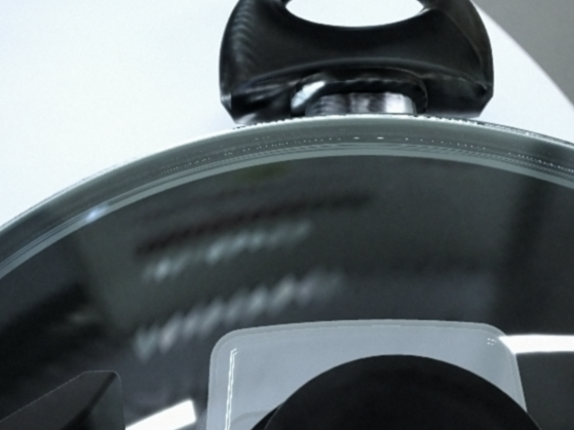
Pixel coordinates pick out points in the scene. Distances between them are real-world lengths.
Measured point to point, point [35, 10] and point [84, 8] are 2.6cm apart.
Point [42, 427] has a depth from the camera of 8.7cm.
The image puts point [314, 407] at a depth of 12.2cm.
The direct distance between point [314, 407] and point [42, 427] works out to 4.6cm.
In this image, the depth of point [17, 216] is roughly 20.8cm.
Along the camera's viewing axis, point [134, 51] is 41.6cm out.
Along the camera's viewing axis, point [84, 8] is 43.9cm out.
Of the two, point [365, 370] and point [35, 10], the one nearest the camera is point [365, 370].
